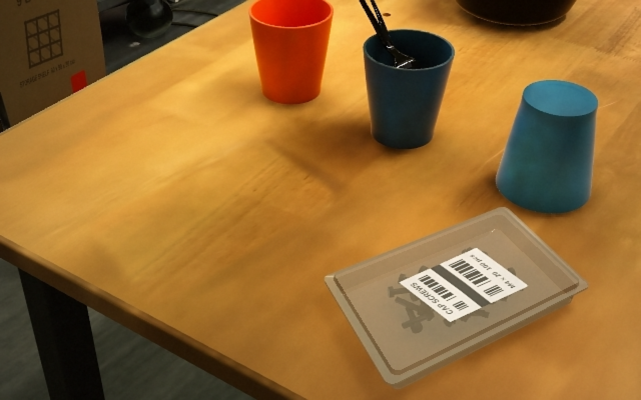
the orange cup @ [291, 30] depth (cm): 77.9
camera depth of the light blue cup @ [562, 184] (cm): 68.9
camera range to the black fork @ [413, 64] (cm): 76.3
